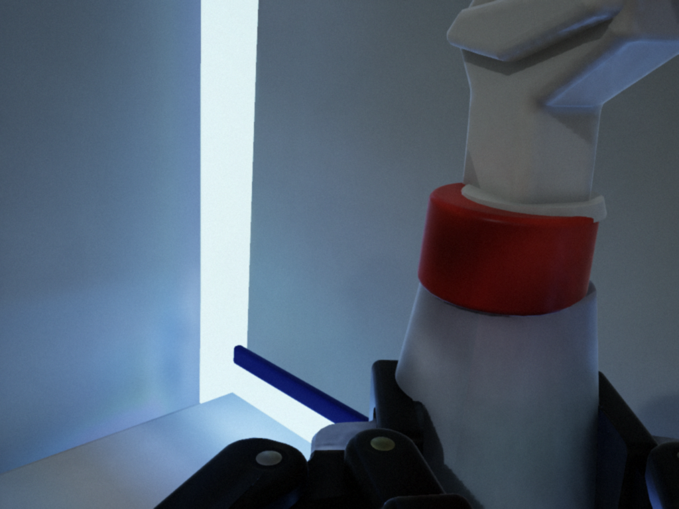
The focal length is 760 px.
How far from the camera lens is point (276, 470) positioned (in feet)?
0.378

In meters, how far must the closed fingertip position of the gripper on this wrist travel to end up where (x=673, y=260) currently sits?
0.220

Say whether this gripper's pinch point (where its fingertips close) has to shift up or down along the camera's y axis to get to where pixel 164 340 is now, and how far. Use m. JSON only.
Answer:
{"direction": "down", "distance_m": 0.033}

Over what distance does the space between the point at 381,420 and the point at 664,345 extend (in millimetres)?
268

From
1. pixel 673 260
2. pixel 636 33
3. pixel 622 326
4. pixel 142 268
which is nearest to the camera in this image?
pixel 636 33

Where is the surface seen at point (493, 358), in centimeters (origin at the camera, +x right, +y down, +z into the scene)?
(2.7, 1.8, 13.5)

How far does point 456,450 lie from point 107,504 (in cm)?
41.4

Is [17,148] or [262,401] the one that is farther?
[262,401]

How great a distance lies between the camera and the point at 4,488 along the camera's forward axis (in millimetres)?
502

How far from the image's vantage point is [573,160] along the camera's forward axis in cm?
13.3

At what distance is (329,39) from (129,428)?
1.065 ft

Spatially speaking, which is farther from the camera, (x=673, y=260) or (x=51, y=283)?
(x=51, y=283)

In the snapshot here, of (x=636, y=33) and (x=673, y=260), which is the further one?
(x=673, y=260)

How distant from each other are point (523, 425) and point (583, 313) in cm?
2.3

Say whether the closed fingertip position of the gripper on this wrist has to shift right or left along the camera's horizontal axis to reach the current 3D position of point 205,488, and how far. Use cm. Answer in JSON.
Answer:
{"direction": "left", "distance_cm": 5.1}

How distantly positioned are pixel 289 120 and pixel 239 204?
9.4 cm

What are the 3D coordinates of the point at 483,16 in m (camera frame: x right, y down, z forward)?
(0.025, -0.041, 0.132)

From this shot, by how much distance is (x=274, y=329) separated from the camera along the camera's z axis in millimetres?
586

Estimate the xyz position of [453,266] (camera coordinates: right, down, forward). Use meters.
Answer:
(0.020, 0.002, 0.133)

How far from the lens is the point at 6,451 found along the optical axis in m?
0.516

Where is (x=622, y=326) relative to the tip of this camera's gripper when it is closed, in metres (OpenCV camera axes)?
(0.108, 0.003, 0.204)

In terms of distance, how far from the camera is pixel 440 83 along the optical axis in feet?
1.417

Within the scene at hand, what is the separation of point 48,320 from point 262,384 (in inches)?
8.19

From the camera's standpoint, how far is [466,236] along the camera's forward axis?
0.131 m

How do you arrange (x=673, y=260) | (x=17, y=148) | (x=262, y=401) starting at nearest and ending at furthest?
1. (x=673, y=260)
2. (x=17, y=148)
3. (x=262, y=401)

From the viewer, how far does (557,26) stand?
0.112 metres

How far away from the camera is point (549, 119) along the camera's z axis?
0.424 ft
